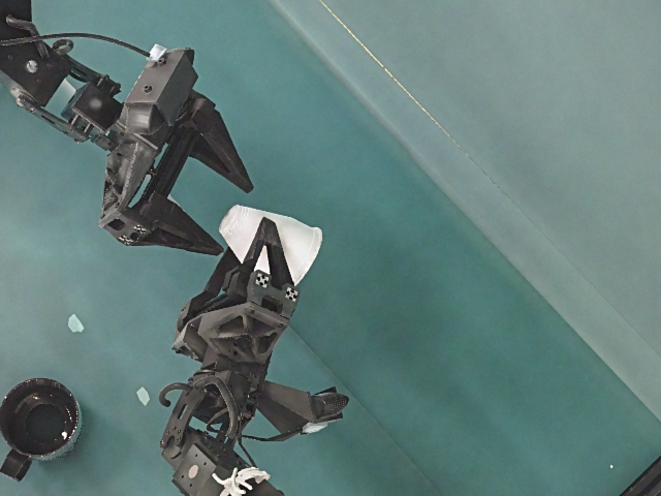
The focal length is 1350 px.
Q: Looking at this photo, what's the depth of the dark handled container at pixel (24, 452)? Give it in feet. Digits only.
A: 4.3
Q: Can you tell me which is farther away, point (265, 187) or point (557, 79)?
A: point (265, 187)
Q: Guess how far point (452, 193) is from the lens. Give it in feet. Digits only.
A: 4.7
Q: Camera distance of point (38, 246)? Give it in feet. Digits only.
A: 4.6
Q: Taking depth into account, what's the distance between point (163, 471) and the dark handled container at pixel (24, 452)? Give it in feet. Digits only.
A: 0.5
Q: Point (359, 29) — depth? Give it in feet. Digits only.
A: 4.6
